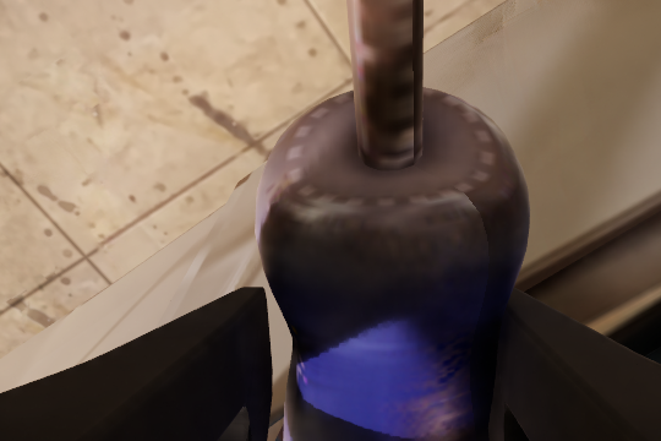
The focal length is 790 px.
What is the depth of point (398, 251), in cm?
6.2
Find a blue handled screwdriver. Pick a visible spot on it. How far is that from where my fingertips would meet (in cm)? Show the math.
Where the fingertips would meet: pixel (378, 333), depth ≈ 9.3 cm
Blue handled screwdriver: pixel (369, 237), depth ≈ 6.2 cm
Forward = object depth - fingertip depth = 6.2 - 9.3 = -3.1 cm
Right of the fingertips ≈ 0.0 cm
Down from the fingertips ≈ -1.2 cm
Distance = sqrt(forward^2 + right^2 + down^2) = sqrt((-3.1)^2 + 0.0^2 + (-1.2)^2) = 3.3 cm
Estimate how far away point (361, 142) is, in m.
0.06
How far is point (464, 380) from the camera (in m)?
0.08
